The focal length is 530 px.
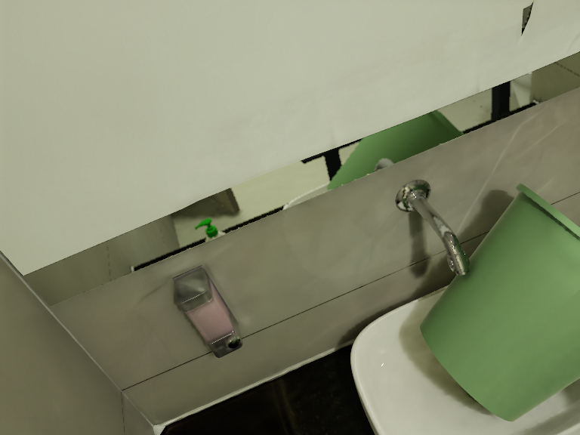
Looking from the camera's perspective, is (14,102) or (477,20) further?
(477,20)

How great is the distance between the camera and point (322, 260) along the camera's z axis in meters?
0.99

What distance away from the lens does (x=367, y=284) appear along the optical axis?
3.534 feet

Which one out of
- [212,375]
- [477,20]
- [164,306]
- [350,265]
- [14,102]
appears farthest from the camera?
[212,375]

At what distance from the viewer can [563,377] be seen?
806 mm

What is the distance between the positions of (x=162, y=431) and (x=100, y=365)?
0.25m

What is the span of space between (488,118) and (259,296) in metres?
0.52

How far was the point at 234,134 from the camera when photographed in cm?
76.9

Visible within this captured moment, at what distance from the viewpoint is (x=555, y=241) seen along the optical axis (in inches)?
30.20

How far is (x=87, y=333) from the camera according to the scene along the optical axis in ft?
3.02

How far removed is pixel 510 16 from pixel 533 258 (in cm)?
36.4

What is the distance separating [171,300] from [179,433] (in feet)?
1.17

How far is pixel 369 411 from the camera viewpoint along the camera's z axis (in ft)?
3.02

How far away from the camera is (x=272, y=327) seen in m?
1.06

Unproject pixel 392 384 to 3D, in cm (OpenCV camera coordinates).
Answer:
(19.9, 32.5, 103.0)

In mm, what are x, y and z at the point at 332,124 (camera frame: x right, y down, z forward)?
(65, -142, 813)

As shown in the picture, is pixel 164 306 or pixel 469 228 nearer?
pixel 164 306
